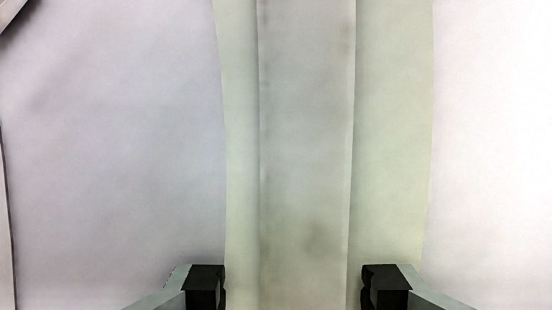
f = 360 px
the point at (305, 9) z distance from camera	3.8 in
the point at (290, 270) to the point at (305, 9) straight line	3.0 in
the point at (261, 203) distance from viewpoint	4.2 in
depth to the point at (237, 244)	4.5 in
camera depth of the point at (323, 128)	4.1 in
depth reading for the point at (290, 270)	4.4 in
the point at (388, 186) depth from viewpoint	4.4 in
